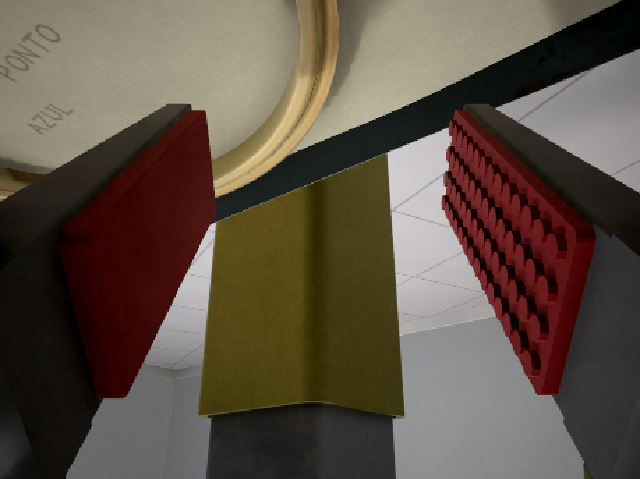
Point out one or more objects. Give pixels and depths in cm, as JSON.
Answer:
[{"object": "wooden embroidery hoop", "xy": [268, 153], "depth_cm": 15.0}]

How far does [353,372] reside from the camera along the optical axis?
0.431 metres

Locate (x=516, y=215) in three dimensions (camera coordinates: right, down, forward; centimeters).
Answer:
(2.4, -0.3, 6.5)

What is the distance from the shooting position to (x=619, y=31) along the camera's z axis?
0.124 meters

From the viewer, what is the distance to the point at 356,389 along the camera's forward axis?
0.427 metres

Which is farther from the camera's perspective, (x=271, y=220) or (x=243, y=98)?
(x=271, y=220)

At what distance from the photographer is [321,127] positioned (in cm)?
15.5

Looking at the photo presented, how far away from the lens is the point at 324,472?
1.257 feet

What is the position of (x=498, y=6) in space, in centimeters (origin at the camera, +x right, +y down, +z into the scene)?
(3.9, -5.2, 11.5)

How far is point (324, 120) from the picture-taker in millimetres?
152

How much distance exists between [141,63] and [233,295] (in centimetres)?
36.5

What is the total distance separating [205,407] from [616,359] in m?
0.447

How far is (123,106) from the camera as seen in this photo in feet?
0.480

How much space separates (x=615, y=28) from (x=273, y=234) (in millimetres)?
373

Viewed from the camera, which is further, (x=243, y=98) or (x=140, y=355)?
(x=243, y=98)

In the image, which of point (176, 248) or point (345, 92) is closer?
point (176, 248)

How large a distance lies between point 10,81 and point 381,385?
0.387 m

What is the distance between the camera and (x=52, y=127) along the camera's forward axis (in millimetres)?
155
